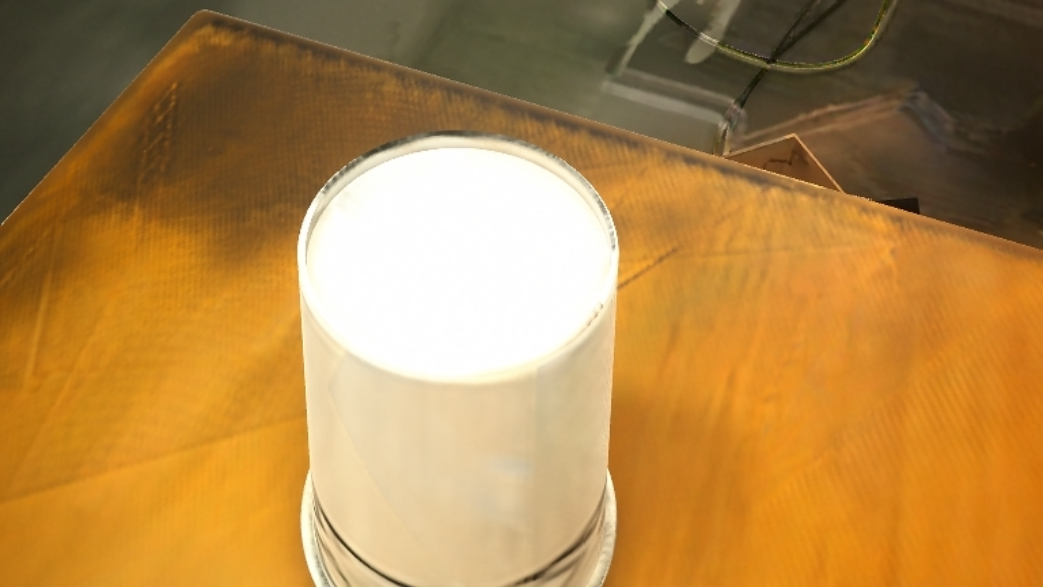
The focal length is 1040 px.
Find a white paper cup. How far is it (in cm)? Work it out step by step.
Location: (435, 428)
Edge pixels: (304, 358), (613, 358)
Apparent span = 613 - 304 = 309 px
Real span ≈ 5.0 cm
Depth = focal length · real span / apparent span = 1040 · 5.0 / 309 = 16.8 cm
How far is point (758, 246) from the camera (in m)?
0.295
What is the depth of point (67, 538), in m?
0.233
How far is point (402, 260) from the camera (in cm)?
16.7
